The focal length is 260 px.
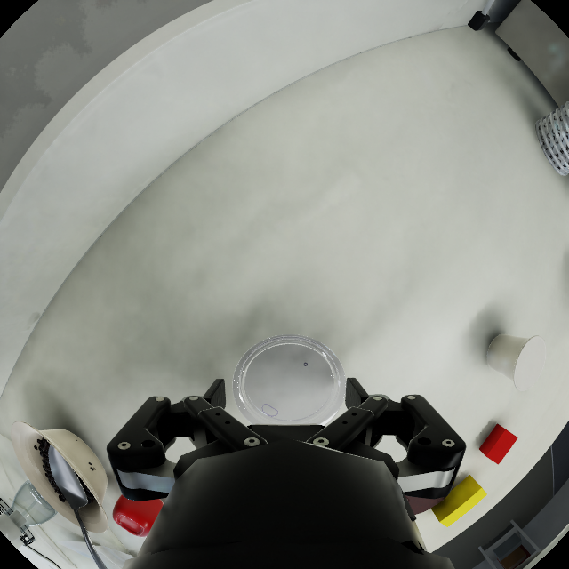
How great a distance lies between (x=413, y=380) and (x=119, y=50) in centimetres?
30.7

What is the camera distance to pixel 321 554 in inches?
0.89

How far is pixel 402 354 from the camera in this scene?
0.19m

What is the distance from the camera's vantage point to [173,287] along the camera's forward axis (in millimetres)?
187

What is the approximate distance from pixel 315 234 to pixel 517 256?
213 mm

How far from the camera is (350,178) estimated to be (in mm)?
186

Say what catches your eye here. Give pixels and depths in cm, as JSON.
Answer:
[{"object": "yellow block", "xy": [451, 506], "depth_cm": 16.8}, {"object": "white bowl", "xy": [98, 484], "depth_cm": 16.0}, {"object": "white small cup", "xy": [516, 361], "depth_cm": 14.0}, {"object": "clear lid", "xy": [287, 369], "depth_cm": 18.1}, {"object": "scoop", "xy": [67, 473], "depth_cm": 15.4}]

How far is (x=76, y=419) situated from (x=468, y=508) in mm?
445

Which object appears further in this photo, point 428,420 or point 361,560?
point 428,420

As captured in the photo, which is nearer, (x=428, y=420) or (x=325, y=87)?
(x=428, y=420)

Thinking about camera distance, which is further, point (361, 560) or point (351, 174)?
point (351, 174)

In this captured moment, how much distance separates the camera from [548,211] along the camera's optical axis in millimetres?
184

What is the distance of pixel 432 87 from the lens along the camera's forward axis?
0.18m

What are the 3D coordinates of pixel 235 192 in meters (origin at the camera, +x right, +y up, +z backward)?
(-0.037, 0.070, -0.186)

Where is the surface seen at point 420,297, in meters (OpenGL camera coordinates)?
(0.108, -0.010, -0.186)

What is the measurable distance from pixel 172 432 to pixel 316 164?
0.20 metres

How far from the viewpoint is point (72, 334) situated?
0.19 m

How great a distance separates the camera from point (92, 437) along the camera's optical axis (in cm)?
19.0
